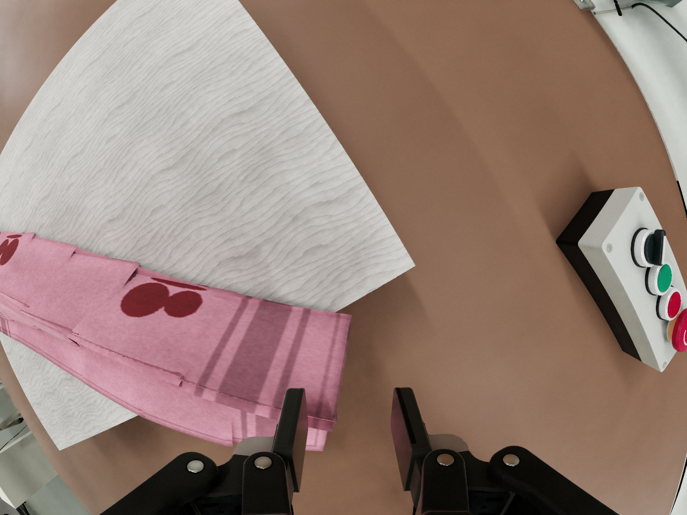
Could you estimate how far the point at (348, 8) is from the camera?
A. 230 millimeters B. 468 millimeters
A.
Along the viewing direction, how far away is the point at (571, 355)?
A. 534 millimeters B. 1166 millimeters C. 244 millimeters
C.
For this image, is the camera closer to the point at (557, 73) or not, when compared with the point at (132, 183)?
A. Yes B. No
B.
In three-dimensional space, how far apart are the point at (656, 388) and the point at (348, 8)?
A. 579 millimeters B. 1609 millimeters C. 965 millimeters
A.
How far back from the lens is the point at (486, 228)?
A. 506 millimeters B. 241 millimeters
B.
Under 570 millimeters from the camera, the point at (656, 388)?
A. Yes B. No
A.
The point at (489, 388) is less than 500 millimeters from camera, true?
A. Yes B. No
A.
distance the point at (571, 355) and the point at (489, 388)
A. 95 millimeters B. 146 millimeters
A.
